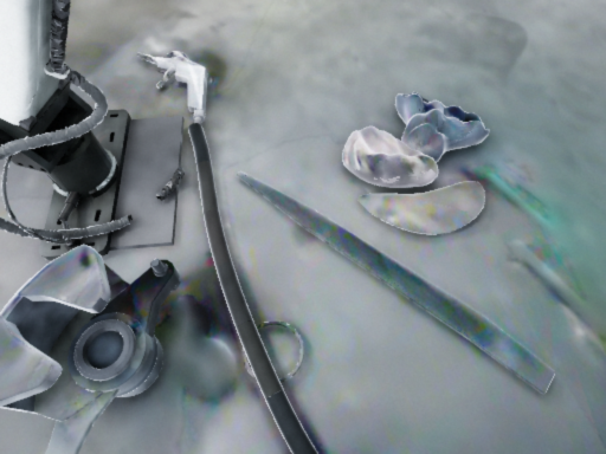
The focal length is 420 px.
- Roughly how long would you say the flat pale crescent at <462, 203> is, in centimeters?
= 11.6
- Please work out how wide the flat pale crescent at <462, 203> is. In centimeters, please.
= 4.6
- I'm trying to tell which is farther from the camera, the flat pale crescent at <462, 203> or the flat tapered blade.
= flat pale crescent
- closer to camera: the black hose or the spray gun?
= black hose
